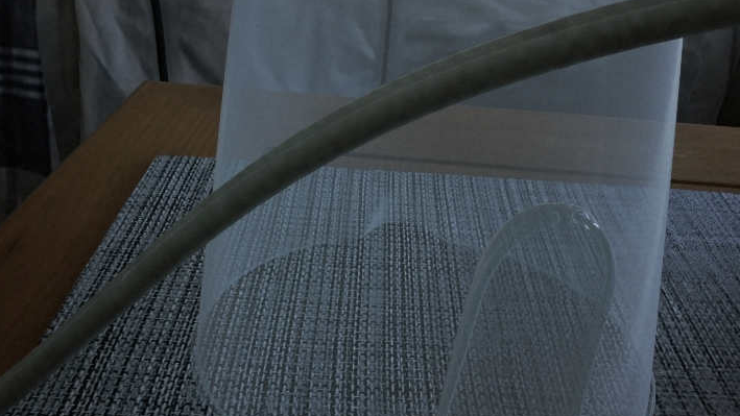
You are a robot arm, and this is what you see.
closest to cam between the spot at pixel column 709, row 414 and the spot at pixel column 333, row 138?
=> The spot at pixel column 333, row 138
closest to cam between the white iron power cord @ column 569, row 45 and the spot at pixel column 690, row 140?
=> The white iron power cord @ column 569, row 45
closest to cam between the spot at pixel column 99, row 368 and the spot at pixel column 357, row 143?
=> The spot at pixel column 357, row 143
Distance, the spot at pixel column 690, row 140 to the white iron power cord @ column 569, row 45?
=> 38.0 cm
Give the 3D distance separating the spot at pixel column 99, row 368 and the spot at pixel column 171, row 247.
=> 16.1 cm
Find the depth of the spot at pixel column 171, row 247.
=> 8.6 cm
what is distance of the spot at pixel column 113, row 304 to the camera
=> 9.1 cm
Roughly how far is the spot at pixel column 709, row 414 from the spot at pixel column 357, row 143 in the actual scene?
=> 19.1 cm
